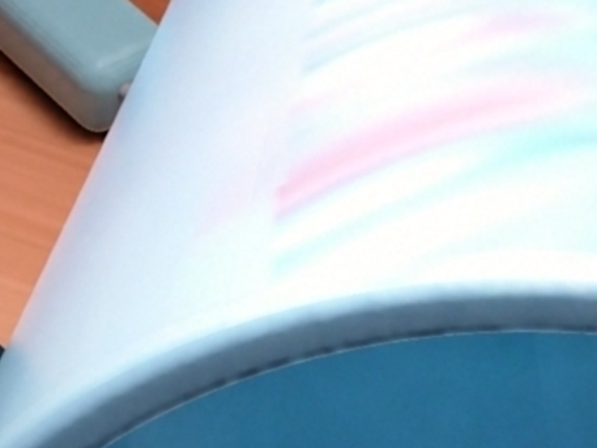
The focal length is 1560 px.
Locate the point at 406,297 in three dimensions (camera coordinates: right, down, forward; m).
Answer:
(0.003, 0.002, 0.046)

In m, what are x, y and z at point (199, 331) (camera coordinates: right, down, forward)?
(-0.003, 0.003, 0.048)

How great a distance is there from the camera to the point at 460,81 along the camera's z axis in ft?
0.196

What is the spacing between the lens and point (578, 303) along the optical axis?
0.151 ft

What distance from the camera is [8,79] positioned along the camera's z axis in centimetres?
19.7

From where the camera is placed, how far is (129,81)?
186 millimetres

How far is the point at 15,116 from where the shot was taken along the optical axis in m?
0.192

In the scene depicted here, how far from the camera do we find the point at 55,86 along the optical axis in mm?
189

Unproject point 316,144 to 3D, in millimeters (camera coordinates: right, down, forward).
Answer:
(1, -3, 57)

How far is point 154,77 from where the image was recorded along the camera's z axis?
79 mm

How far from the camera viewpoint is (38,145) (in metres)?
0.189

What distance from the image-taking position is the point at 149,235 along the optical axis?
0.188 ft
